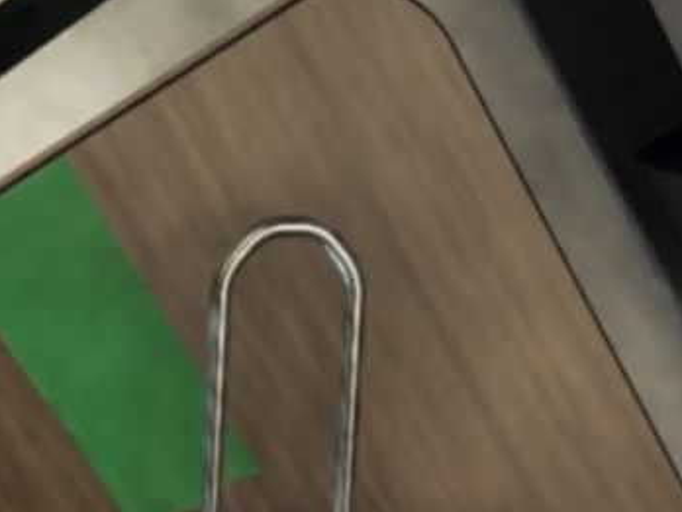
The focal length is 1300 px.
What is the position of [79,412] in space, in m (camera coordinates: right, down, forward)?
(-0.041, 0.025, 0.203)

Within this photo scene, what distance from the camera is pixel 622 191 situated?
3.006ft

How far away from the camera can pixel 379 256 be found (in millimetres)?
207

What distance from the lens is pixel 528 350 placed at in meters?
0.215

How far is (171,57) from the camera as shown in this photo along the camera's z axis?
891mm

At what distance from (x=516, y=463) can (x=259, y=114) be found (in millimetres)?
71

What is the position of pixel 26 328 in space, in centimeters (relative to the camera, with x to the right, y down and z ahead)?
(-4.9, 1.1, 19.9)

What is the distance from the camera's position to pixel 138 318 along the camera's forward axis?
0.202m

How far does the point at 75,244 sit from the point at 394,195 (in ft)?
0.162

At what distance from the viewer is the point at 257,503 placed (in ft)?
0.696

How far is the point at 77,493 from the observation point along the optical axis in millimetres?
206

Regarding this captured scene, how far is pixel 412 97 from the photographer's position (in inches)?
8.00

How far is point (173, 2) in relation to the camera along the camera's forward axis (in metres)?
0.884

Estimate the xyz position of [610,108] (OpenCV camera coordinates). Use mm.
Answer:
(169, -92, 904)
